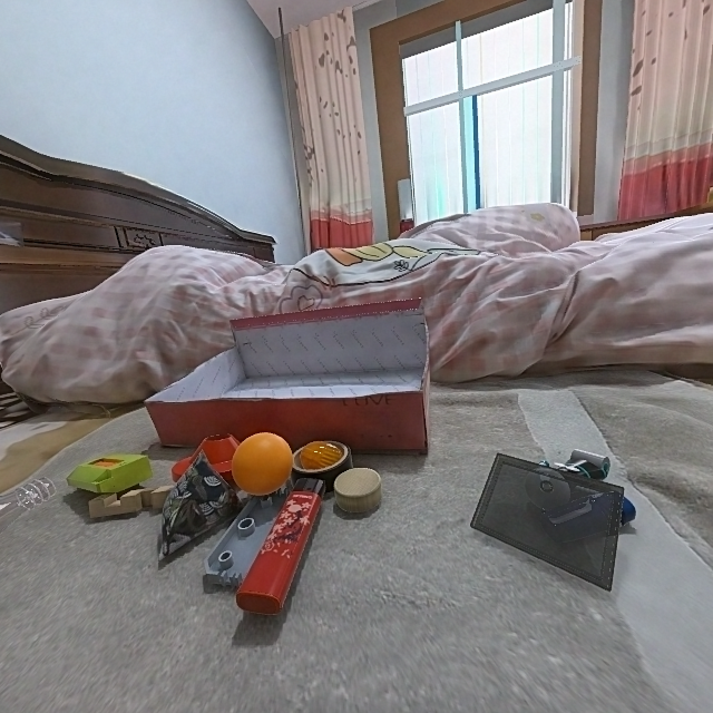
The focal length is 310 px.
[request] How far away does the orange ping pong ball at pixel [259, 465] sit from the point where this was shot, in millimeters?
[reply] 196
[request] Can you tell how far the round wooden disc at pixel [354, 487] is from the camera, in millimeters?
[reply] 201
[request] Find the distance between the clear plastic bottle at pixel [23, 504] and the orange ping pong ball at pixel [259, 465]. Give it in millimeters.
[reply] 183
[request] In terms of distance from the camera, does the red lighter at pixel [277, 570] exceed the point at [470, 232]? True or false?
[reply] False
